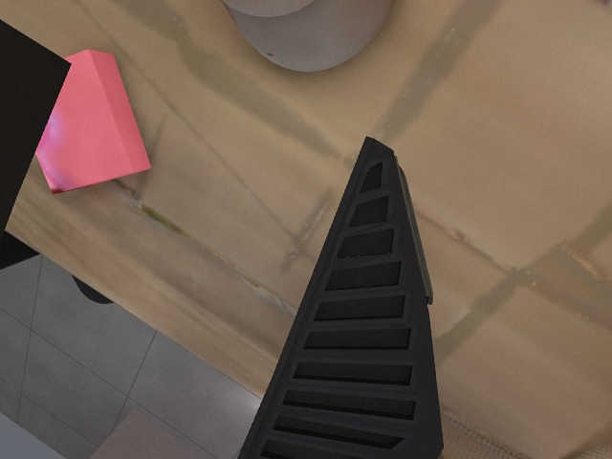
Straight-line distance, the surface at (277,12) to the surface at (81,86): 10 cm.
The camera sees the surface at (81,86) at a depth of 11 cm.
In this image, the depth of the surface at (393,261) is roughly 4 cm.
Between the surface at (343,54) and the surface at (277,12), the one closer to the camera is the surface at (277,12).
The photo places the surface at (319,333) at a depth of 5 cm.
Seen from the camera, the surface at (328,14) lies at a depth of 7 cm.
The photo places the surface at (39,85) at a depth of 7 cm.
